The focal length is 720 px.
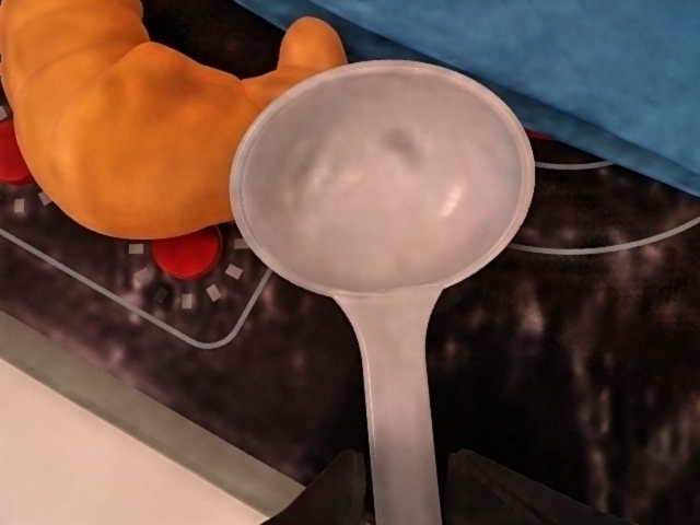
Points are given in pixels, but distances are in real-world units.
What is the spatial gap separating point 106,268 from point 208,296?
1.9cm

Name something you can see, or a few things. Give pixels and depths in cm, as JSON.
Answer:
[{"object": "ladle", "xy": [348, 158], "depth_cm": 10.6}]

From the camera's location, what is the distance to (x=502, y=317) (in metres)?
0.122

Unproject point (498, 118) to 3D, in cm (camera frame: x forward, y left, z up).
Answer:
(9.6, -2.0, 1.9)

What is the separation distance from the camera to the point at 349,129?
4.09 inches

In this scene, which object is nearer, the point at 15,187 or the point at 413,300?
the point at 413,300

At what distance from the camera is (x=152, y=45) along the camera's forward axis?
0.113 meters

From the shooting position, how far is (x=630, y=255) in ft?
0.401

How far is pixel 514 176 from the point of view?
0.328ft

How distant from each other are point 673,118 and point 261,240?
7.1 centimetres

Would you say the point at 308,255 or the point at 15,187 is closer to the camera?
the point at 308,255

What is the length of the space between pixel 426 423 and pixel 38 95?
0.077 meters

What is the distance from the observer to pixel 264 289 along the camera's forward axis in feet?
0.410

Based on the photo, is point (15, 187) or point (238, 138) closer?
point (238, 138)

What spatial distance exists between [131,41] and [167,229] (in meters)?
0.033

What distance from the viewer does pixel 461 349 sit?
0.398 ft

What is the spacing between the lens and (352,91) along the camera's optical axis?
9.9 centimetres

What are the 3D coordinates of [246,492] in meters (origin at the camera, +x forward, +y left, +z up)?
(0.119, 0.017, -0.038)
